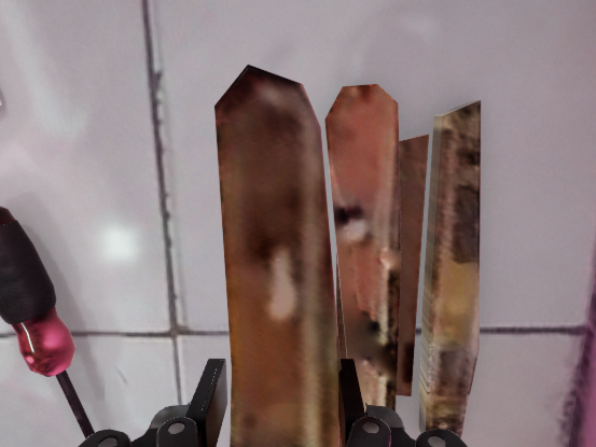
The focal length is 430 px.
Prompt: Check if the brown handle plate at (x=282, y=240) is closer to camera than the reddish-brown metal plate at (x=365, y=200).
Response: Yes.

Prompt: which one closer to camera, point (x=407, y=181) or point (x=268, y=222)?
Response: point (x=268, y=222)

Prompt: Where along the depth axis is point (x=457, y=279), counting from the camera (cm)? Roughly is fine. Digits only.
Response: 26

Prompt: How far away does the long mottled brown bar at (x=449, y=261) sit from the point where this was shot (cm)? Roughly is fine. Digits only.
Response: 26

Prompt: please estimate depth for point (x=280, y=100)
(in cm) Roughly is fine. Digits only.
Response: 14

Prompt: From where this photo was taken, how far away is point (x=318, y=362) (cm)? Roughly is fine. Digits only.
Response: 16

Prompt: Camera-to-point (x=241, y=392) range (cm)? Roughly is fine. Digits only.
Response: 17

